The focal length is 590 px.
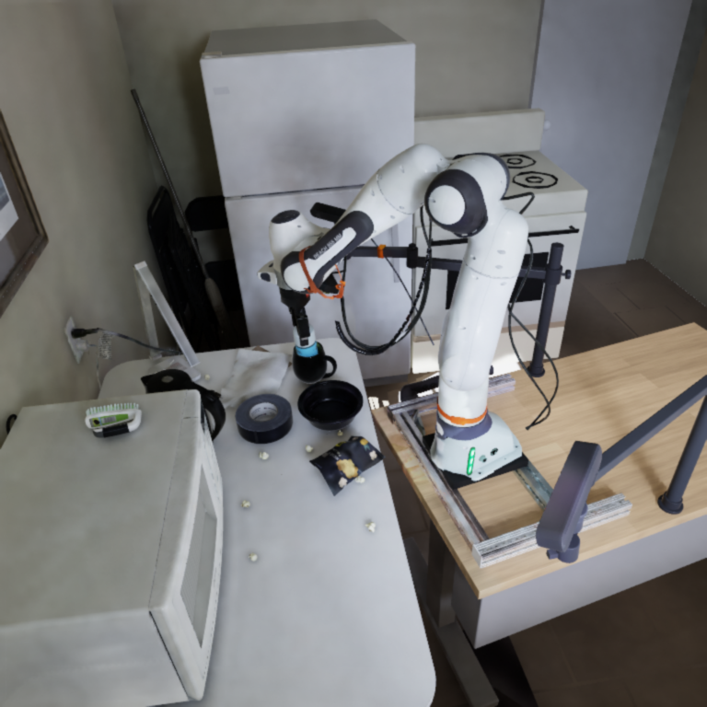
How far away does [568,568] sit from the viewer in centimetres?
131.2

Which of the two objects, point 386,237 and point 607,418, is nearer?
point 607,418

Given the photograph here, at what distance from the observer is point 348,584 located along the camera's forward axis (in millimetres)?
1244

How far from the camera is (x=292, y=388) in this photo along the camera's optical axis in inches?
70.15

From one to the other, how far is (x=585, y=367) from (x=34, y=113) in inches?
67.73

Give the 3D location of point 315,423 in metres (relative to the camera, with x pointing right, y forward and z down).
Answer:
(-0.104, 1.610, 0.192)

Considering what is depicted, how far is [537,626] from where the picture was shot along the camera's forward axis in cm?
192.3

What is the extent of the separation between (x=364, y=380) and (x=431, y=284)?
0.592 meters

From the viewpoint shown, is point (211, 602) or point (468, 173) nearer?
point (468, 173)

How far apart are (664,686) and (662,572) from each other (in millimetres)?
527

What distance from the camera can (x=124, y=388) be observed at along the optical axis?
1.817m

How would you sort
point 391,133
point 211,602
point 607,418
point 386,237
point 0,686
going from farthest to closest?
point 386,237, point 391,133, point 607,418, point 211,602, point 0,686

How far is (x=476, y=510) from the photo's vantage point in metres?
1.381

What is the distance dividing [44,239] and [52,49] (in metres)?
0.689

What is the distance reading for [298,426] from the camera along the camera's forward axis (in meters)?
1.643

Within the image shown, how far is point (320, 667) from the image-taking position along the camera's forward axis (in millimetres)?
1106

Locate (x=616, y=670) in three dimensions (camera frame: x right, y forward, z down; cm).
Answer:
(80.0, 180.1, 96.6)
